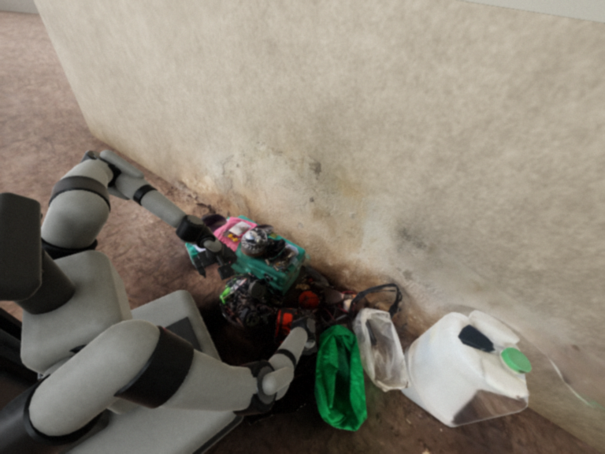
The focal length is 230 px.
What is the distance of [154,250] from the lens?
1.20 meters

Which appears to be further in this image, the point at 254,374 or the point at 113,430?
the point at 113,430

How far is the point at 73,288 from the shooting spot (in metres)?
0.37

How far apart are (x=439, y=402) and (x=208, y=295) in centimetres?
100.0

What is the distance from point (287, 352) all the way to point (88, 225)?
1.653 feet

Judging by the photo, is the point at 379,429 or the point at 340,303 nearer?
the point at 379,429

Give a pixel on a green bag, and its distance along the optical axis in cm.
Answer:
(336,411), 76.6 cm

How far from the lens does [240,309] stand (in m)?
0.97

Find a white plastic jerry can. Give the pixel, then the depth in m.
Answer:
[469, 386], 0.683 m

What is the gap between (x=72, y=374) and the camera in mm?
272

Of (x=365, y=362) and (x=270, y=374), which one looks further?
(x=365, y=362)

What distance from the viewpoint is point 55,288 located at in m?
0.34

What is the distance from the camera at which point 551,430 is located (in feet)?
2.93

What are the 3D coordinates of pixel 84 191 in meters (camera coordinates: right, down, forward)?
(-0.412, -0.066, 0.433)

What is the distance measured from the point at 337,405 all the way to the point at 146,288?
929mm

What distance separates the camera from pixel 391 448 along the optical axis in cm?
77.7

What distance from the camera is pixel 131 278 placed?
1.07 m

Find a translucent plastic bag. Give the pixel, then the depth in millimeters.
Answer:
(376, 361), 880 millimeters

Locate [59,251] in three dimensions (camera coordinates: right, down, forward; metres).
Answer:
(-0.455, 0.045, 0.429)

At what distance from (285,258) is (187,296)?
0.41 metres
